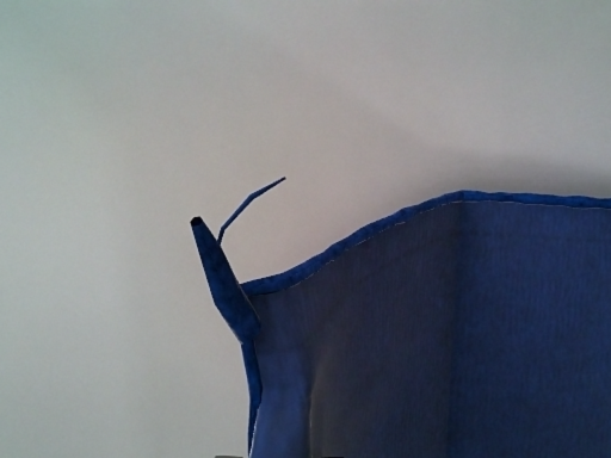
(1) Find the real distance, not the image one, between pixel [386, 317] and pixel [246, 408]. I need it in mm.
Solution: 73 mm
(2) How far is pixel [246, 408] from where the picture was taken? I need it in mm.
Solution: 207 mm
(3) Compute the depth of pixel [116, 184] in camera coordinates. I need it in mm.
Solution: 200 mm
(4) Do you think pixel [136, 413] or pixel [264, 420] is closer to the camera?
Solution: Pixel [264, 420]
(5) Work out how far pixel [383, 456] is from the camera's viewpoint. I need it in mm.
Solution: 161 mm
(6) closer to camera: pixel [386, 317] or pixel [587, 371]?
Solution: Pixel [386, 317]
(7) need distance pixel [116, 184] to pixel [383, 456]
I need it in mm.
Solution: 100 mm
(8) Any idea how far pixel [264, 420] is from pixel [136, 413]? I need it in mm.
Solution: 118 mm
